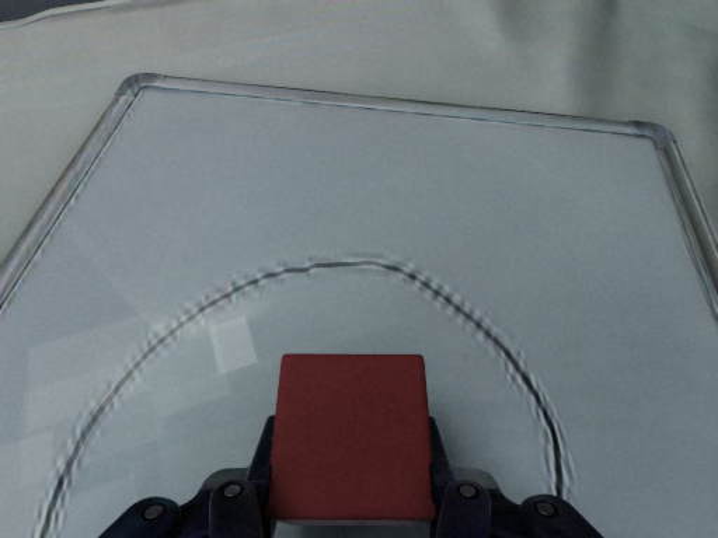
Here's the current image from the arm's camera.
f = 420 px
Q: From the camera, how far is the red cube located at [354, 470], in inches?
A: 5.0
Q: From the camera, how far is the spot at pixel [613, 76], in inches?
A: 13.8
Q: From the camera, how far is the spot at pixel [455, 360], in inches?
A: 8.1
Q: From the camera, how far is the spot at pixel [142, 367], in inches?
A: 7.9
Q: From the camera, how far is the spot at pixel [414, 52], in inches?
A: 14.4
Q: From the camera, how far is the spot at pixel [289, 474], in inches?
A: 5.0
